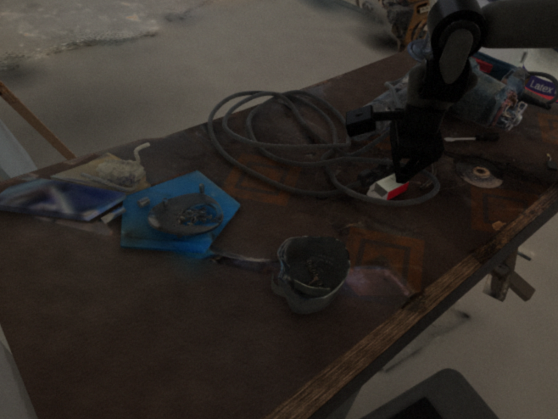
Need depth of the grey power cord near (375, 175) from the camera.
A: 34 cm
B: 72 cm
C: 50 cm

B

Need depth of the flat blue slab near (68, 203) from the camera.
A: 31 cm
B: 65 cm

B

Need depth of the surface at (543, 62) from the camera.
A: 214 cm
B: 22 cm
C: 100 cm
D: 47 cm

A

Need depth of the surface at (203, 221) from the camera.
A: 64 cm
B: 106 cm
C: 176 cm

A

Need depth of the surface at (386, 123) from the camera.
A: 81 cm
B: 136 cm

A

Need depth of the surface at (470, 18) from the camera.
A: 51 cm
B: 32 cm

A

